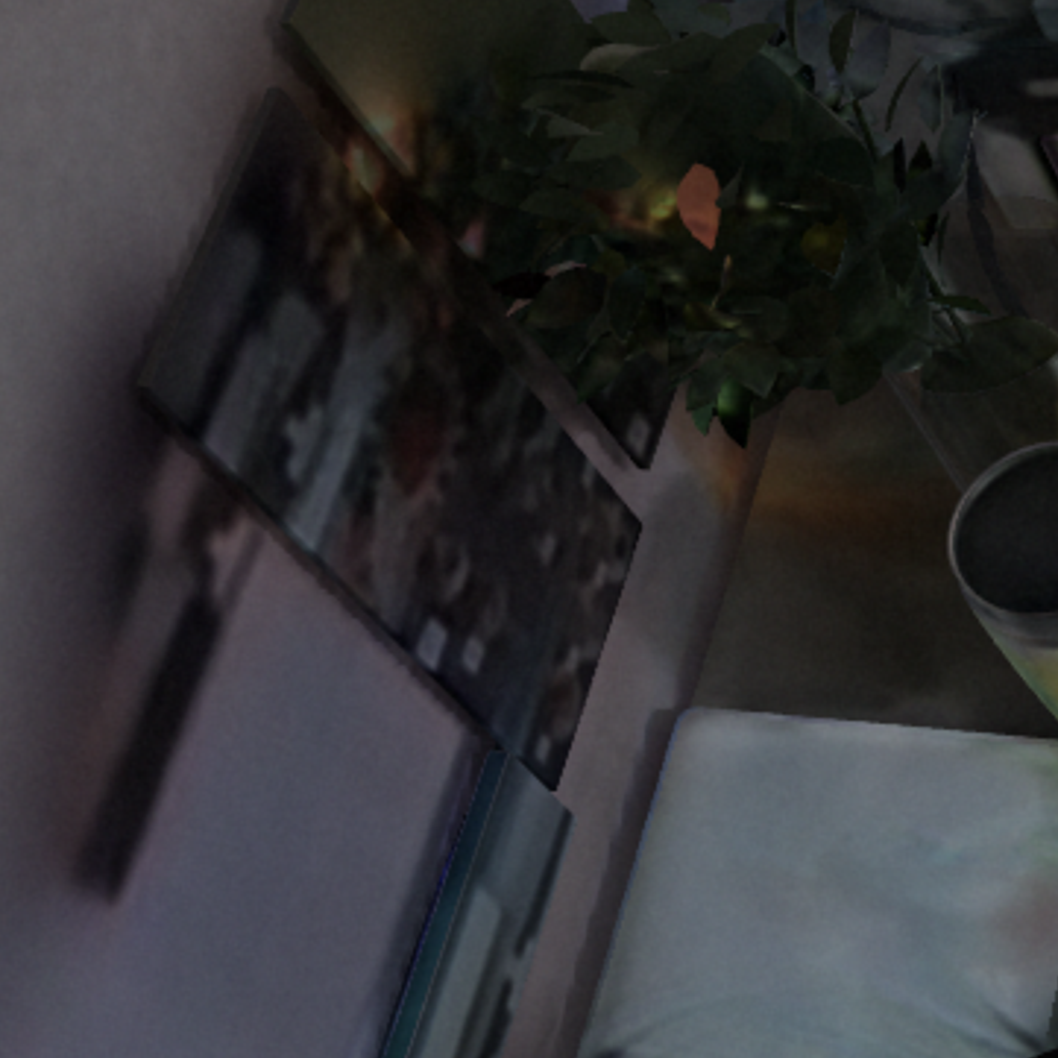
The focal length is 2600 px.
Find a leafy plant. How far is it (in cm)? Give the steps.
Position in the image: (719, 121)
Edge pixels: (501, 295), (972, 124)
Apparent span = √((972 − 501)² + (295 − 124)²) = 501 px
Real span ≈ 21.9 cm
Distance from the camera = focal length × real span ÷ apparent span = 2600 × 21.9 ÷ 501 = 113.7 cm
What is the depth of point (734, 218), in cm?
108.9
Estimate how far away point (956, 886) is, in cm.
120.0
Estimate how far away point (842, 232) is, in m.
1.05
